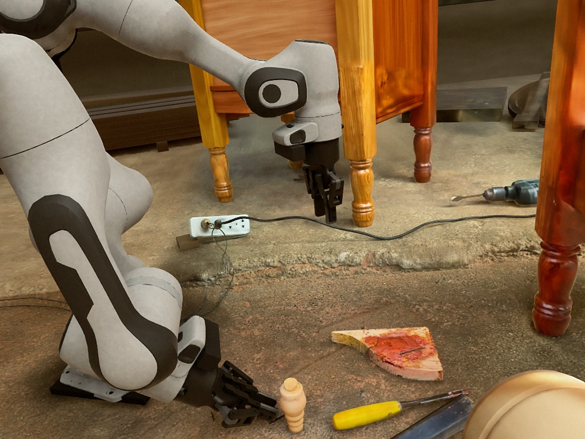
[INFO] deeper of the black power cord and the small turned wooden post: black power cord
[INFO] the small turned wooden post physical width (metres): 0.041
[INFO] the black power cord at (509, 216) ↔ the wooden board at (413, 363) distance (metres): 0.641
